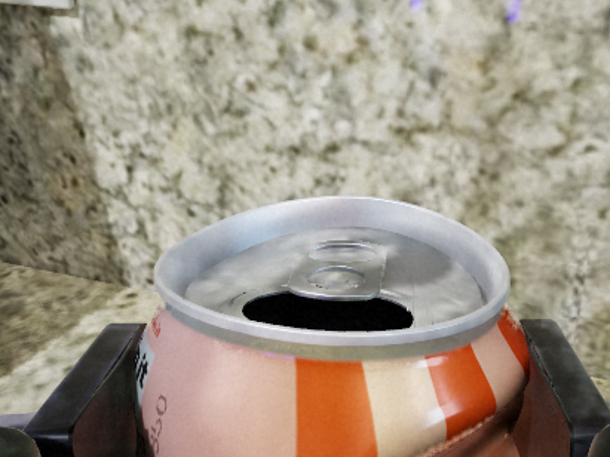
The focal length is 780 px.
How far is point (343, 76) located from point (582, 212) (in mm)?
114

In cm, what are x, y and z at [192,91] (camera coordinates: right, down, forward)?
(-5.1, -6.3, 35.7)

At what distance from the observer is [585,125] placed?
0.967 feet

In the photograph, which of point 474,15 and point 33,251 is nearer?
point 474,15

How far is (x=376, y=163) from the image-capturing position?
338 millimetres

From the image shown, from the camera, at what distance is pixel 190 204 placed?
387 millimetres

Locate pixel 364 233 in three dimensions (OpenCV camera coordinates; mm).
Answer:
(11, 1, 139)

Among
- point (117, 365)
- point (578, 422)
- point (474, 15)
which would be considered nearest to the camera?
point (578, 422)

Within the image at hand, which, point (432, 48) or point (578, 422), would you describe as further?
point (432, 48)

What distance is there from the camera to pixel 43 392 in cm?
35.3

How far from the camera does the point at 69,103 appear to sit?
387 mm

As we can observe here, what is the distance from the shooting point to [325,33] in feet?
1.047

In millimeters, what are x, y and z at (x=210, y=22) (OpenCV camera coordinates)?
(-41, -89, 338)

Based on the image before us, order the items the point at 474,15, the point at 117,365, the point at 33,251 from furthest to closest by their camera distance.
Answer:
1. the point at 33,251
2. the point at 474,15
3. the point at 117,365

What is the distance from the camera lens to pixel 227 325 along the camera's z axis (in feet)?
0.326

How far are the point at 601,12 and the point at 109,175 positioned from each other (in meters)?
0.246

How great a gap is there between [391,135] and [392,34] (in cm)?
4.3

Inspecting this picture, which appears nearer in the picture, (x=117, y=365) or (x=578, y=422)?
(x=578, y=422)

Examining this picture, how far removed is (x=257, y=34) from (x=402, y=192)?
92 mm

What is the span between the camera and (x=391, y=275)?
12.3cm

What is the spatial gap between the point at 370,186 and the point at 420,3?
8.4 centimetres

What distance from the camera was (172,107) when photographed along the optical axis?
0.365 m

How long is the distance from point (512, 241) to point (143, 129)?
0.181m
